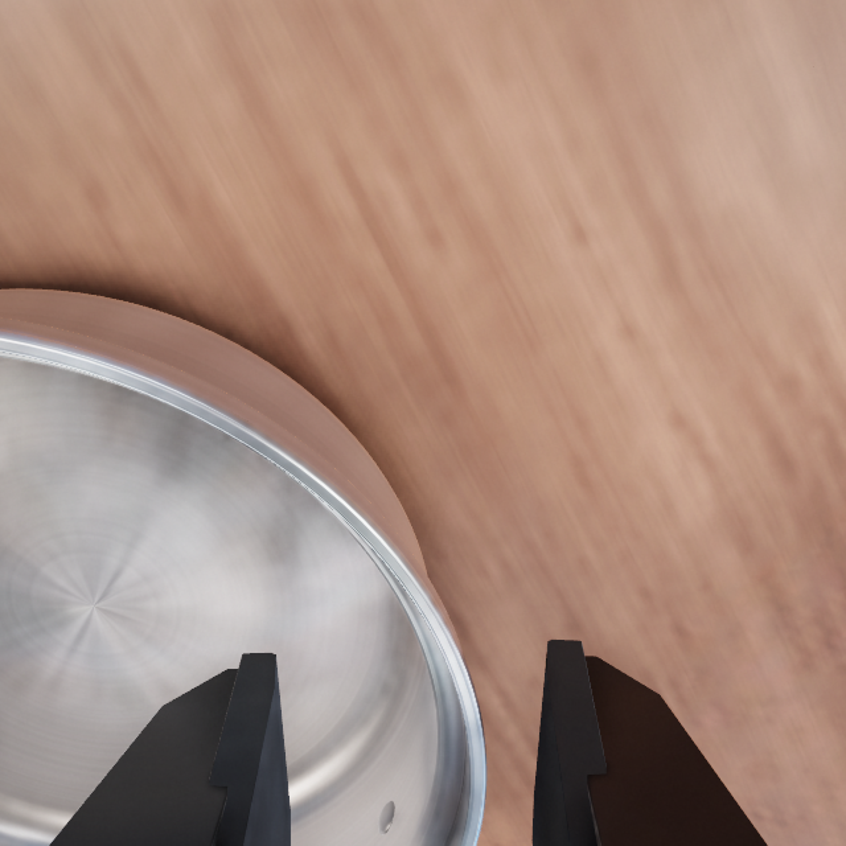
**Is the gripper pointing at the surface at <697, 356> tightly enough, meaning within 3 centimeters? (Y/N)**
N

**Is the gripper pointing at the surface at <764, 688> tightly enough, meaning within 3 centimeters? (Y/N)**
N

**Is the gripper pointing at the surface at <621, 173> tightly enough, meaning within 2.4 centimeters? (Y/N)**
N

**I'd like the distance from the camera to the surface at <621, 173>. Give it in centimetres.**
Close to 10 centimeters.

